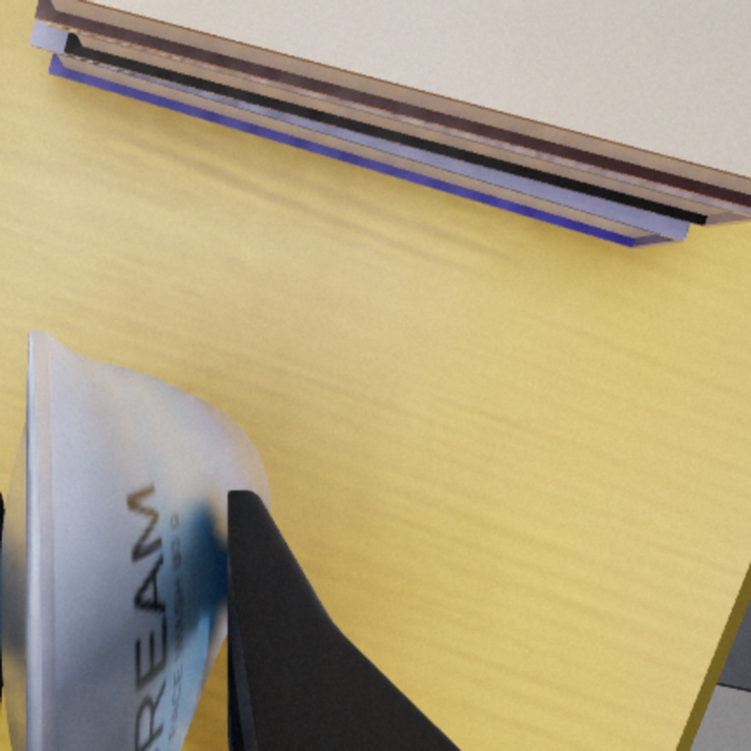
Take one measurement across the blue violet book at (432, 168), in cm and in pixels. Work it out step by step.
True span: about 17.2 cm
Opposite edges: (29, 42), (671, 243)
Apparent span = sqrt((671 - 29)^2 + (243 - 42)^2) = 673 px
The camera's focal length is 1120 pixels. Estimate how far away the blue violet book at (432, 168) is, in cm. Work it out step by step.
Distance from the camera = focal length * true span / apparent span = 1120 * 17.2 / 673 = 28.6 cm
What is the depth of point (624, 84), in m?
0.209
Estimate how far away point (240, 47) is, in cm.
22.4
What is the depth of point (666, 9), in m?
0.208
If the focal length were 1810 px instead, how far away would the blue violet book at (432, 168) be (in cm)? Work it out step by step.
Distance from the camera = focal length * true span / apparent span = 1810 * 17.2 / 673 = 46.3 cm
